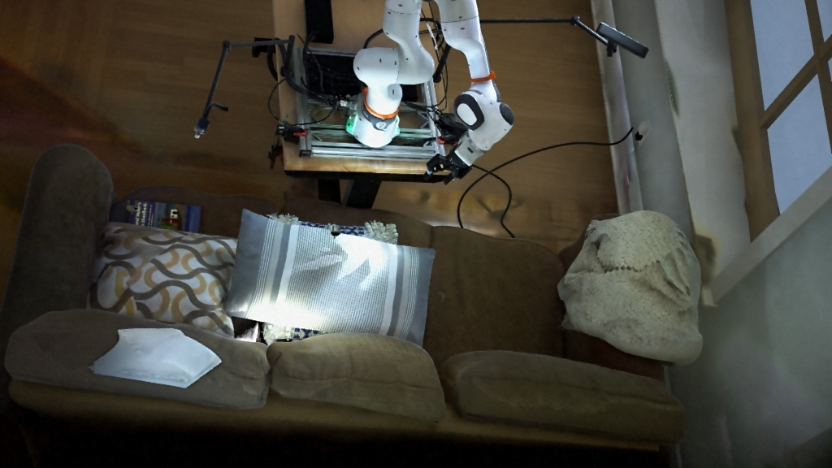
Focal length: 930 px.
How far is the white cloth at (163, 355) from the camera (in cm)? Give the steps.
Real size ≈ 27.6 cm
Endpoints: (113, 347), (218, 364)
Size in pixels = √((218 - 113)² + (364 - 347)²) = 106 px
Depth = focal length · real size / size in pixels = 930 · 27.6 / 106 = 242.2 cm
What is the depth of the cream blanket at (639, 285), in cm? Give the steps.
Real size ≈ 48.1 cm
Endpoints: (619, 349), (663, 214)
Size in pixels = √((663 - 619)² + (349 - 214)²) = 142 px
Depth = focal length · real size / size in pixels = 930 · 48.1 / 142 = 315.0 cm
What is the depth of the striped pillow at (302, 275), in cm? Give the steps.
Real size ≈ 62.6 cm
Endpoints: (234, 261), (427, 301)
Size in pixels = √((427 - 234)² + (301 - 261)²) = 197 px
Depth = focal length · real size / size in pixels = 930 · 62.6 / 197 = 295.5 cm
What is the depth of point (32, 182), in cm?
287.6
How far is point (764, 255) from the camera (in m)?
3.094
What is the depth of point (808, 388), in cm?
281.3
